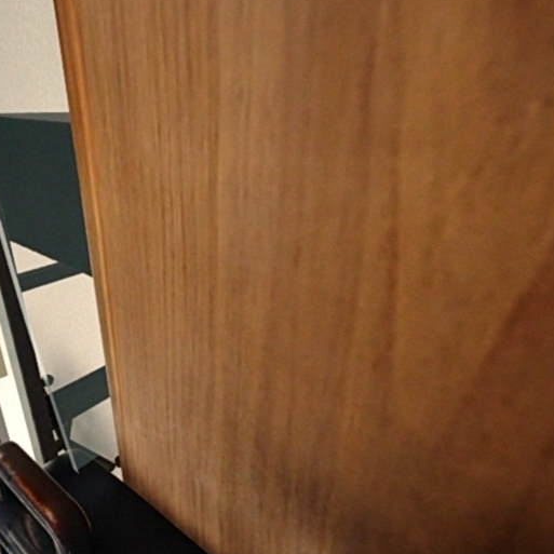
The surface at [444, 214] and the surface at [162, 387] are 0.11 meters apart.
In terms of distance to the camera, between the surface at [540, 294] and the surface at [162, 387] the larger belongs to the surface at [162, 387].
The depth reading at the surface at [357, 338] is 0.09 meters.
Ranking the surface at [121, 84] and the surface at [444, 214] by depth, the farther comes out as the surface at [121, 84].
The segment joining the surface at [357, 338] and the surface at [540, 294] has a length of 0.03 meters.
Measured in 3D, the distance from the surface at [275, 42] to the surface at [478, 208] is 0.05 meters.
